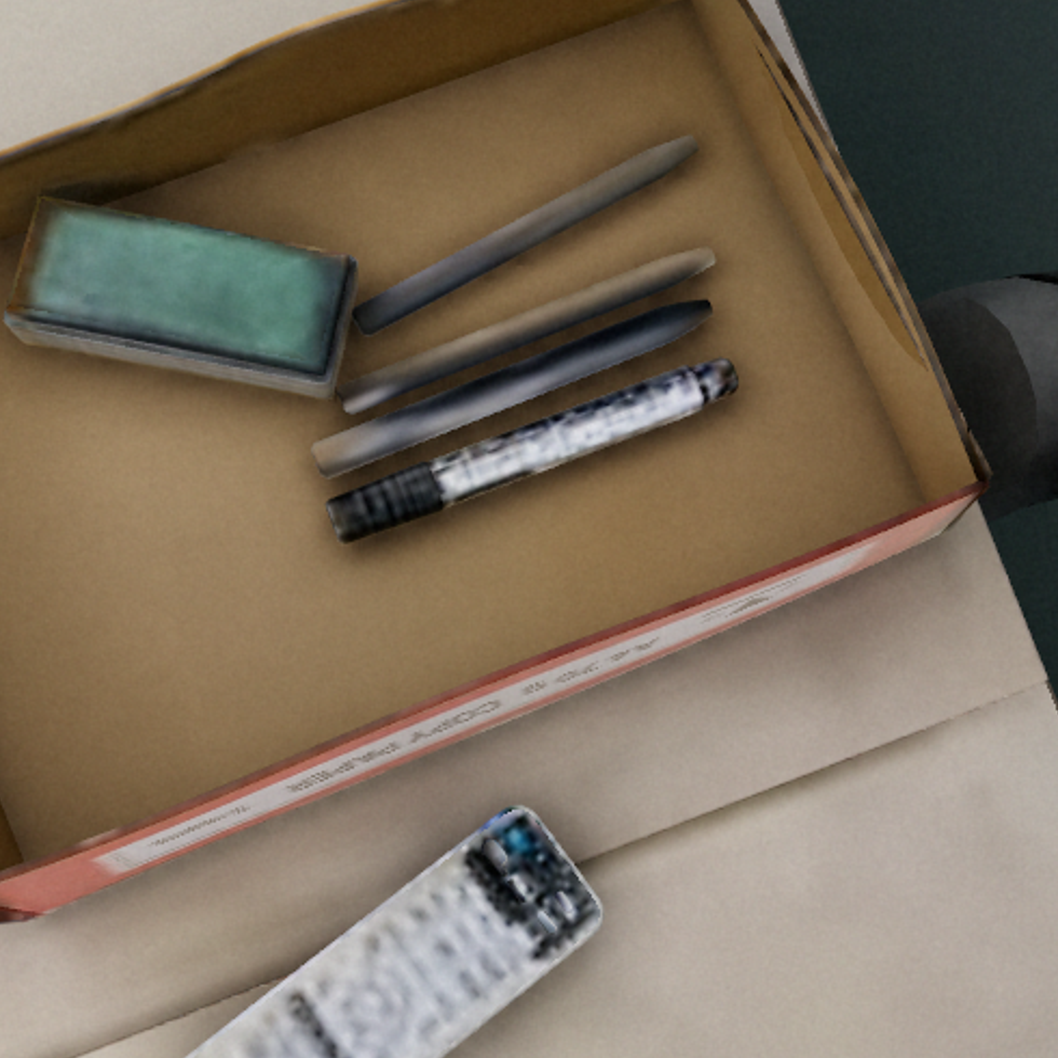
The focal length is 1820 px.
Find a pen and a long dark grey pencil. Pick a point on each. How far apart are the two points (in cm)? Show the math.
Pen: at (372, 435), depth ≈ 60.8 cm
Long dark grey pencil: at (484, 262), depth ≈ 63.1 cm
Gap across the image ≈ 6.9 cm
Depth gap = 63.1 - 60.8 = 2.3 cm
Total distance = sqrt(gap across the image^2 + depth gap^2) = sqrt(6.9^2 + 2.3^2) = 7.3 cm
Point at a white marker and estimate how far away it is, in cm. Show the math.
Pixel: (670, 389)
Edges: (436, 484), (736, 372)
Apparent span = sqrt((736 - 436)^2 + (484 - 372)^2) = 320 px
Physical span ≈ 10.9 cm
Depth = focal length * physical span / apparent span = 1820 * 10.9 / 320 = 62.0 cm
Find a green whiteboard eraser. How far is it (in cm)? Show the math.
Pixel: (277, 303)
Edges: (17, 266), (349, 329)
Apparent span = sqrt((349 - 17)^2 + (329 - 266)^2) = 338 px
Physical span ≈ 10.9 cm
Depth = focal length * physical span / apparent span = 1820 * 10.9 / 338 = 58.7 cm
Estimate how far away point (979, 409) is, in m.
0.731
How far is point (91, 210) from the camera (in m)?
0.601
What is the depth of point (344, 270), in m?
0.603
